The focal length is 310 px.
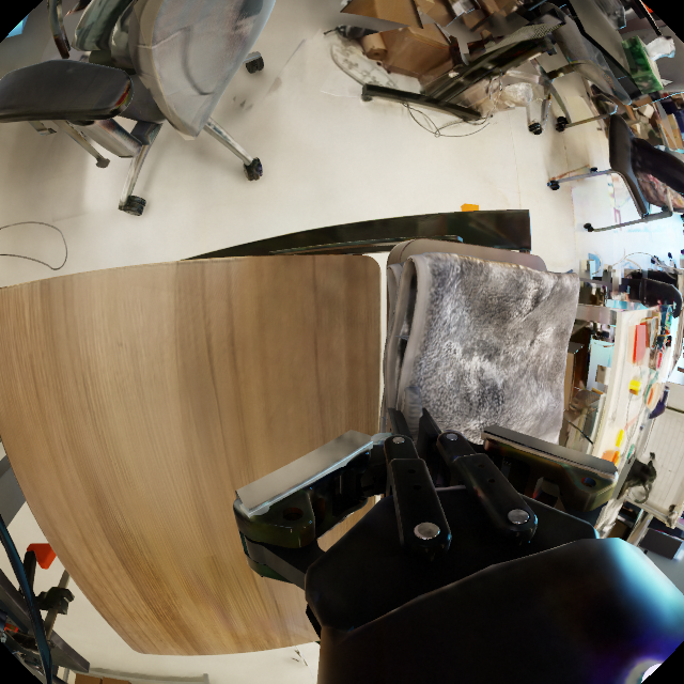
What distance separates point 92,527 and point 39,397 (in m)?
0.166

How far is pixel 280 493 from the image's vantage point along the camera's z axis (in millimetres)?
81

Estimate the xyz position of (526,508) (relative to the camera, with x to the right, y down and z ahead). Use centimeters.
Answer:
(5.0, 4.5, 6.6)

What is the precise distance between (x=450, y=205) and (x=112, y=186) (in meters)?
1.227

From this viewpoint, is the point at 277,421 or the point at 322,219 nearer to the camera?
the point at 277,421

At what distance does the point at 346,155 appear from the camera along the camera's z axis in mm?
953

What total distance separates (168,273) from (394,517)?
255 mm

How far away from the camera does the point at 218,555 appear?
0.295 m

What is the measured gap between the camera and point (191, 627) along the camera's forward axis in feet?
0.980

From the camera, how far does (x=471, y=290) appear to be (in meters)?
0.158

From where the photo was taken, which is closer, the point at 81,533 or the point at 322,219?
the point at 81,533

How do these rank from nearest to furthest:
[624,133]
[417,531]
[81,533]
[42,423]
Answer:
[417,531]
[42,423]
[81,533]
[624,133]

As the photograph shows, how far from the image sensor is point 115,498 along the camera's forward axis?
0.808 feet

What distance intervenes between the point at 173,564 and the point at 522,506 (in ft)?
1.324

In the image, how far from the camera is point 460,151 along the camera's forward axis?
109.0cm

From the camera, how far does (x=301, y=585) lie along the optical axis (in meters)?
0.065

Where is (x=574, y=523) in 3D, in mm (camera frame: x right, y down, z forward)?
(66, 52, 61)
